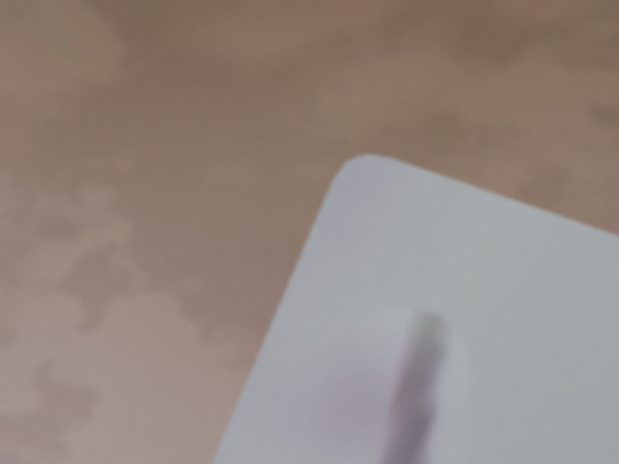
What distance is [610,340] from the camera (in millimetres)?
1456

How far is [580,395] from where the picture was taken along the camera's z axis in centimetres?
144.2

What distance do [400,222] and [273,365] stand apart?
11.0 centimetres

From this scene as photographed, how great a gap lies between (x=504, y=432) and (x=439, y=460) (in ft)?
0.125

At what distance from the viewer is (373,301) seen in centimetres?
146.7

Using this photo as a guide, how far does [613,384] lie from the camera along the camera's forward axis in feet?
4.740

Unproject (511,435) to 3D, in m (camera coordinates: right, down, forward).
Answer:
(0.108, 0.109, 1.433)

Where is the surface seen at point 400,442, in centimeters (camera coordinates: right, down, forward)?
(4.9, 11.2, 143.3)

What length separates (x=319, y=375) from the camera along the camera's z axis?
1.449 metres

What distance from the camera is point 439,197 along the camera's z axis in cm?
149.2

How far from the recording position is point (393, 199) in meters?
1.492

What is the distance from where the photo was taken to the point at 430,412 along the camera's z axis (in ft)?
4.723

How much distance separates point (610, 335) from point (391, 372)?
0.121 m

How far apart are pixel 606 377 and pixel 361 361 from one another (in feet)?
0.434

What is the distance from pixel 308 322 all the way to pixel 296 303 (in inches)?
0.50

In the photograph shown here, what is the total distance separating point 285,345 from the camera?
1457 millimetres

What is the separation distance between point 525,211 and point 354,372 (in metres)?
0.135

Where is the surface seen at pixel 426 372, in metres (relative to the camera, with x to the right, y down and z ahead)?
(0.063, 0.076, 1.449)
